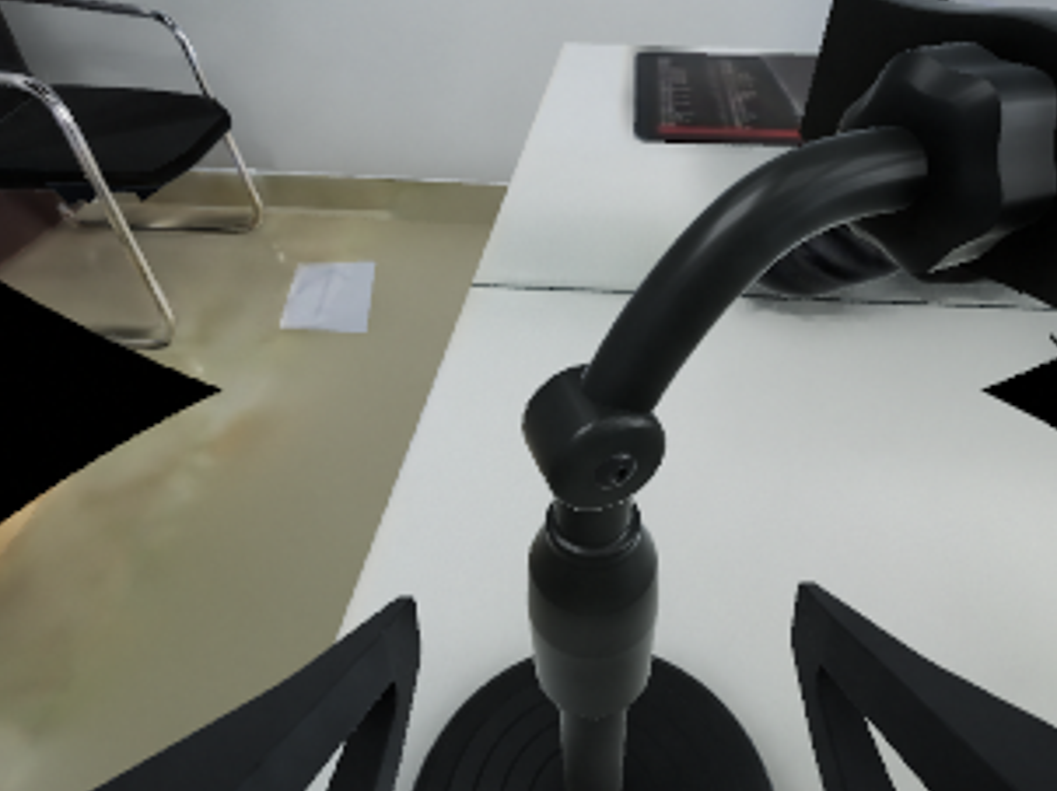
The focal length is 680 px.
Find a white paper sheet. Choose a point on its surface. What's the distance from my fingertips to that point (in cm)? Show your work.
Where the fingertips would meet: at (605, 616), depth ≈ 12.5 cm
White paper sheet: at (323, 295), depth ≈ 175.0 cm
Forward = object depth − fingertip depth = 175.0 − 12.5 = 162.5 cm
Right of the fingertips ≈ -72.1 cm
Down from the fingertips ≈ -25.7 cm
Total distance = √(forward² + right² + down²) = √(162.5² + (-72.1)² + (-25.7)²) = 179.6 cm
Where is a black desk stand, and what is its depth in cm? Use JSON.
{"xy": [957, 99], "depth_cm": 7.8}
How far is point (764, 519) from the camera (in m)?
0.301
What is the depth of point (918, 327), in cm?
41.2
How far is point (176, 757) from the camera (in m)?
0.072
